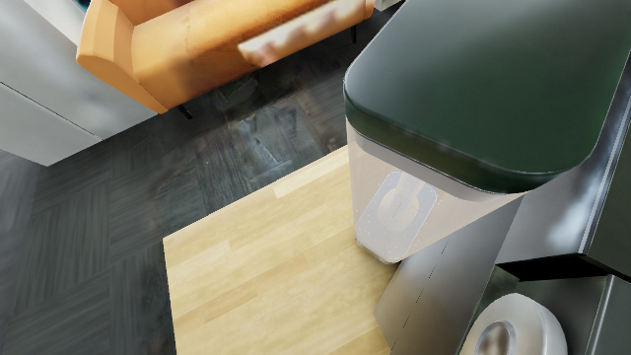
1. How much distance separates the camera from the water tank at (419, 209)? Roughly is fine.
0.11 m
2. What is the true 3D distance from the spot at (337, 331) to the water tank at (419, 209)? Roughly is fine.
0.28 m
3. From this vantage point, how far off is the spot at (303, 157)? Roughly is fine.
1.32 m
4. Does the spot at (295, 220) lie beyond 0.2 m of the camera? Answer yes or no.
yes
5. Would the spot at (517, 289) be more than 0.051 m from the camera in this shot? Answer yes or no.
yes
6. Estimate the distance that separates the spot at (581, 337) and the spot at (325, 113). Roughly is fine.
1.46 m
7. Is the gap between the camera and the spot at (337, 331) smaller than 0.2 m? Answer yes or no.
no
8. how far away is the spot at (325, 113) from the camera in this shot
Roughly is fine.
1.44 m
